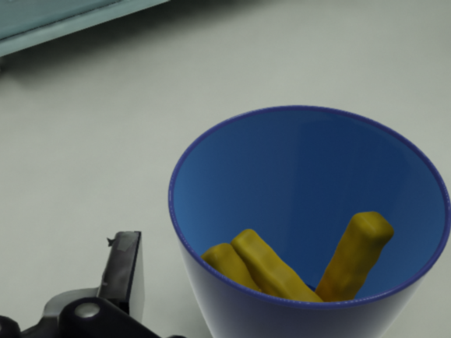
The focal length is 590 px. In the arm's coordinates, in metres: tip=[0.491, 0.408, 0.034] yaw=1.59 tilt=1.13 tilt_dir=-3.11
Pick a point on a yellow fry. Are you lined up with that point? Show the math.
Yellow fry: pixel (360, 234)
Spot straight below the gripper: (281, 325)
Error right in the image ≈ 0.024 m
Error up in the image ≈ 0.014 m
Image right, in the arm's axes = (cos(yaw), sin(yaw)) = (cos(1.59), sin(1.59)) = (-0.019, 1.000)
Image up, in the arm's axes = (-sin(yaw), cos(yaw)) = (-1.000, -0.019)
Move = error right × image right + error up × image up = 0.024 × (-0.019, 1.000) + 0.014 × (-1.000, -0.019) = (-0.014, 0.024) m
Target = tip + move = (0.491, 0.408) + (-0.014, 0.024) = (0.477, 0.432) m
Length of the move = √((-0.014)² + 0.024²) = 0.028 m
Lined up (within 0.02 m)? 0.028 ≥ 0.02, so no
